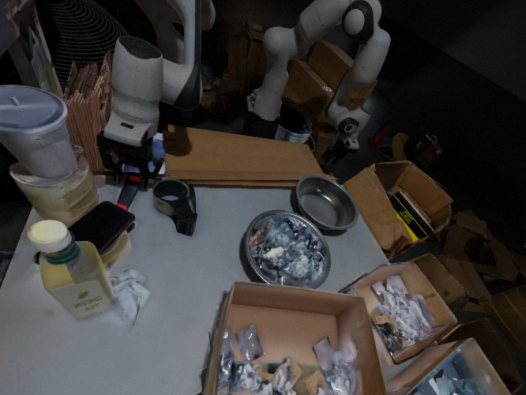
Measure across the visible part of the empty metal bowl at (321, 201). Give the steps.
True size ≈ 25.1 cm
Opposite edges: (297, 182), (353, 225)
Size in the image = sqrt((353 - 297)^2 + (225 - 182)^2) = 71 px
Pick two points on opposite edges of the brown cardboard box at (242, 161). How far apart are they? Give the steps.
True size ≈ 66.5 cm
Opposite edges: (165, 154), (322, 170)
Size in the image = sqrt((322 - 165)^2 + (170 - 154)^2) = 158 px
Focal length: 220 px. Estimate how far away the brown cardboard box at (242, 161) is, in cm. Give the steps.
Distance = focal length * true size / size in the image = 220 * 66.5 / 158 = 92.6 cm
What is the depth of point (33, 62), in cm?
44.4
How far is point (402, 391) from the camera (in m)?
0.466
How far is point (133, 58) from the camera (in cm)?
41.1
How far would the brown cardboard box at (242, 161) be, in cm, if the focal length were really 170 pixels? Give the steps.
Distance = focal length * true size / size in the image = 170 * 66.5 / 158 = 71.6 cm
